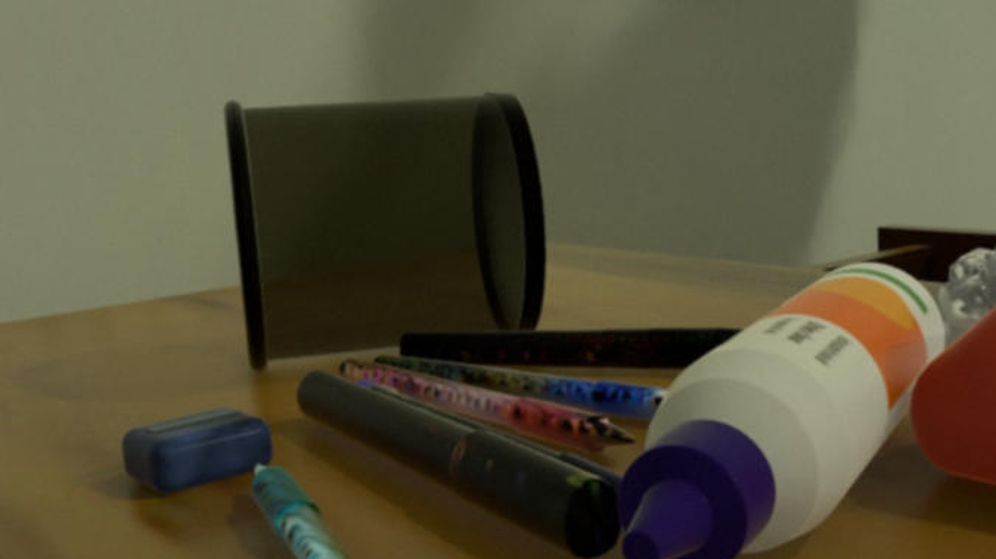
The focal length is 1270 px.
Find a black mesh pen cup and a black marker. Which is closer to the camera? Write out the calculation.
Black mesh pen cup: at (453, 185), depth: about 39.5 cm
Black marker: at (430, 443), depth: about 27.6 cm
Comparison: 27.6 < 39.5
Closer to the camera: black marker
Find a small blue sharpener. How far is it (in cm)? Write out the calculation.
Location: (201, 452)
Edge pixels: (124, 467), (271, 432)
Size in pixels = sqrt((271 - 124)^2 + (467 - 432)^2) = 151 px
Actual size: about 3.5 cm
Distance = focal length * actual size / size in pixels = 1270 * 3.5 / 151 = 29.4 cm
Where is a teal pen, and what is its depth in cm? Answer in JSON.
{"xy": [288, 519], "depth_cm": 24.5}
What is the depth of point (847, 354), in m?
0.244
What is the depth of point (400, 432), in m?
0.289
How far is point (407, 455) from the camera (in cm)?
28.5
